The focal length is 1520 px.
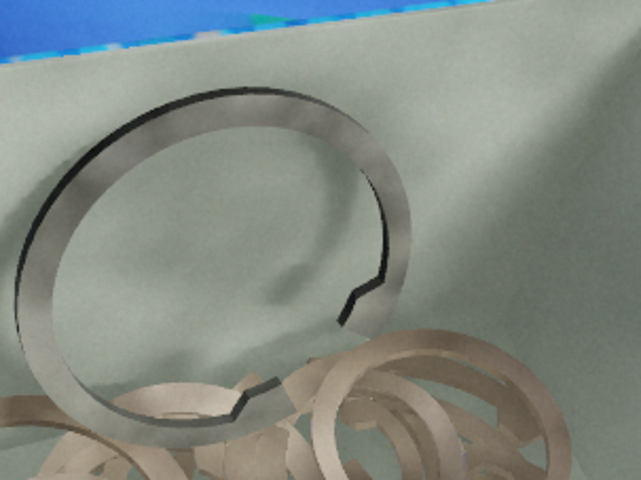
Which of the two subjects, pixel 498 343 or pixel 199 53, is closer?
pixel 199 53

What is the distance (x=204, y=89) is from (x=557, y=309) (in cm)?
10.0

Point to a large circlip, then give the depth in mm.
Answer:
(70, 396), 241 mm

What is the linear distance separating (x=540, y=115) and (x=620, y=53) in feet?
0.055

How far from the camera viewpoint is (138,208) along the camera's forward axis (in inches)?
9.45

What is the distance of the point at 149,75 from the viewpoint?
21.7 centimetres

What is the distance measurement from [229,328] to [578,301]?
6.6 centimetres

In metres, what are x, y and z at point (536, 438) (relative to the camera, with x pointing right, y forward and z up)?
(0.041, 0.290, -0.038)

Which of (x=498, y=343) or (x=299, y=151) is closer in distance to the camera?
(x=299, y=151)

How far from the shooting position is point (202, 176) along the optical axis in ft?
0.787

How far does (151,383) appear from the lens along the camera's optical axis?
0.925ft

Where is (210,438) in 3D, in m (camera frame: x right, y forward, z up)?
(-0.019, 0.257, -0.034)

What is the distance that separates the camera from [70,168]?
8.92 inches

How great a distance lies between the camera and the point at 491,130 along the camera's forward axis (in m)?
0.260

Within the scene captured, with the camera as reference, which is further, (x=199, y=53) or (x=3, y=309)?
(x=3, y=309)

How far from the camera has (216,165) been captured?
23.9cm

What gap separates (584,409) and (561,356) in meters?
0.011

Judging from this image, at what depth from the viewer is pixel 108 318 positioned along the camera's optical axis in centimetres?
26.0
